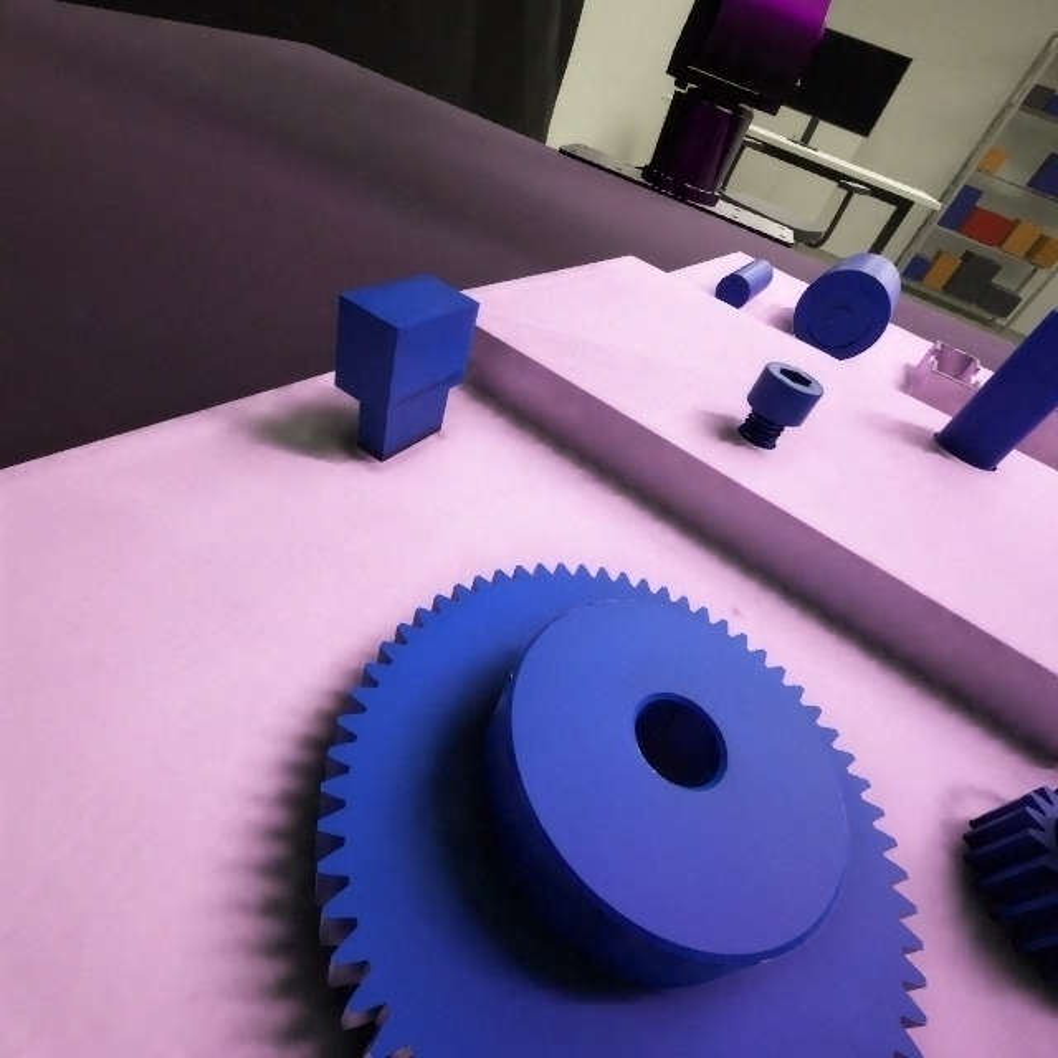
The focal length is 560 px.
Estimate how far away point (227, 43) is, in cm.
38.2
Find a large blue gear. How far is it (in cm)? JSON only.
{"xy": [609, 875], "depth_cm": 4.1}
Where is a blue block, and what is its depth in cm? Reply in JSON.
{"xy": [420, 318], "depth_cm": 8.5}
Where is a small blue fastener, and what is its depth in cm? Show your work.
Pixel: (789, 387)
Edge pixels: (752, 443), (801, 369)
Size in pixels = sqrt((801 - 752)^2 + (443 - 369)^2) = 89 px
Actual size ≈ 1.7 cm
Depth = focal length * actual size / size in pixels = 560 * 1.7 / 89 = 10.7 cm
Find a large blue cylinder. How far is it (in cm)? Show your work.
Pixel: (837, 309)
Edge pixels: (811, 284), (889, 322)
Size in pixels = sqrt((889 - 811)^2 + (322 - 284)^2) = 87 px
Actual size ≈ 3.0 cm
Depth = focal length * actual size / size in pixels = 560 * 3.0 / 87 = 19.3 cm
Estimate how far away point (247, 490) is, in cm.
8.7
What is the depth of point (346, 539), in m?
0.085
